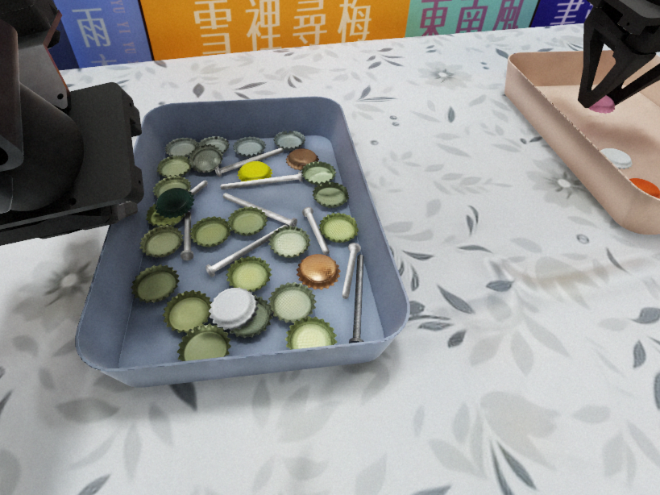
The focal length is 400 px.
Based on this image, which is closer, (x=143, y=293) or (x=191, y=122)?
(x=143, y=293)

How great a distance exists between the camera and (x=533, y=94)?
42.4 cm

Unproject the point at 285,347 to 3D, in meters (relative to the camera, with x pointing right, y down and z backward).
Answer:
(-0.028, 0.063, -0.256)

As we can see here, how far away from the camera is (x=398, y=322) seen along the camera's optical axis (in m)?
0.24

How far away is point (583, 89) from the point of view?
39.7 centimetres

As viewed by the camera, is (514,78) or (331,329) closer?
(331,329)

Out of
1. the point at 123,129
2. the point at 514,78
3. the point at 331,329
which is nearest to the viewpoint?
the point at 123,129

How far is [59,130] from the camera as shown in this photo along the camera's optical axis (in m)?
0.18

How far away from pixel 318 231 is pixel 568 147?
258mm

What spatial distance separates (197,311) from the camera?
0.27 m

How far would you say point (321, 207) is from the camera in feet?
1.12

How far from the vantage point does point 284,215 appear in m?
0.33

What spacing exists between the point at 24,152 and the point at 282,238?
18.1cm

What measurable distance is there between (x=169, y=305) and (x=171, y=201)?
0.09m

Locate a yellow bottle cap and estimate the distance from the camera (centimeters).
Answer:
(246, 172), 35.9 centimeters

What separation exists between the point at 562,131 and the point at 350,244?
0.25 m

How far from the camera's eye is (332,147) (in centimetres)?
40.0

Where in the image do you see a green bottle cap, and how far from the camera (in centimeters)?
[239,274], 29.0 centimeters

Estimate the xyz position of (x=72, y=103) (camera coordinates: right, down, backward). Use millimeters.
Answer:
(-135, -76, -202)
